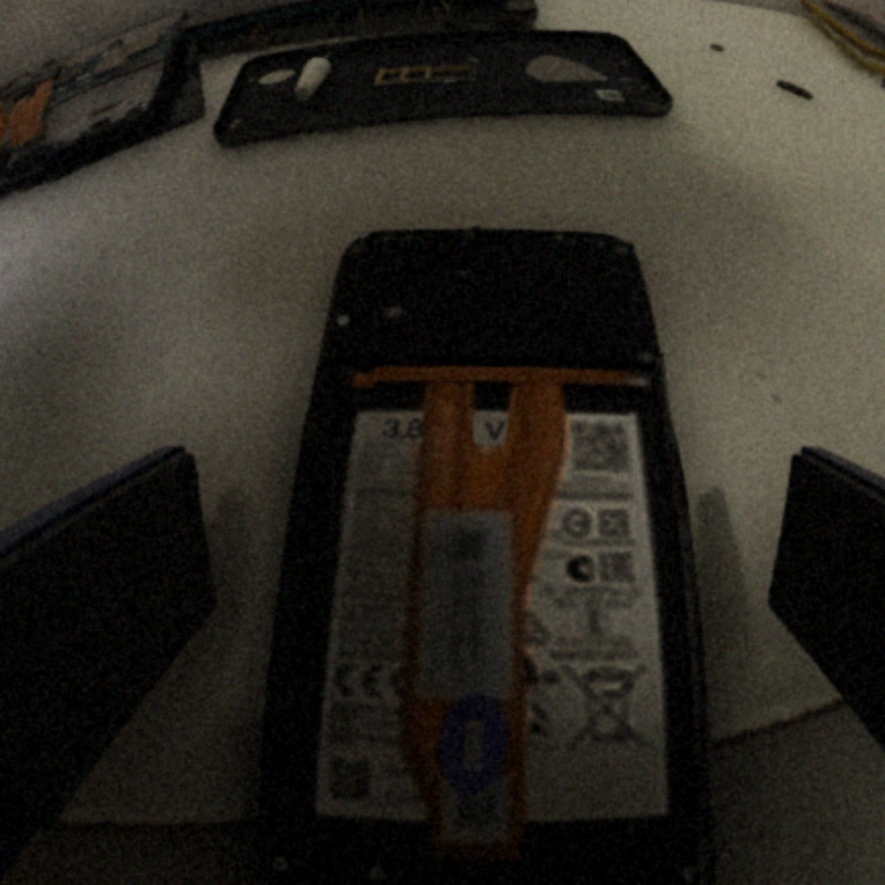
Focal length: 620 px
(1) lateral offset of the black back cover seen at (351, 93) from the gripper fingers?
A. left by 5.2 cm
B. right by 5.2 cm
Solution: A
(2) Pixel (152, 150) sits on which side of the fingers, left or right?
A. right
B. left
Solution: B
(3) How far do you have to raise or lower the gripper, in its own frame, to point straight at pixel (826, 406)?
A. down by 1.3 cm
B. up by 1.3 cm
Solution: B
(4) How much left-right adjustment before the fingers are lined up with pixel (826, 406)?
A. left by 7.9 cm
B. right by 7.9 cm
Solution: B
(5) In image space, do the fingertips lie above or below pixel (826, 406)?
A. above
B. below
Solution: B
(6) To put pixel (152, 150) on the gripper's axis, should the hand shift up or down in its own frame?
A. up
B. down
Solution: A
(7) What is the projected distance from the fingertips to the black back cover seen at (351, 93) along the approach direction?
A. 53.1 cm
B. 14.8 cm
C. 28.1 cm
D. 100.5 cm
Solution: B
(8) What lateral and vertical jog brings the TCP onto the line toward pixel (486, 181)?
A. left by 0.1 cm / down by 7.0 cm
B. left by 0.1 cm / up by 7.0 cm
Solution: B
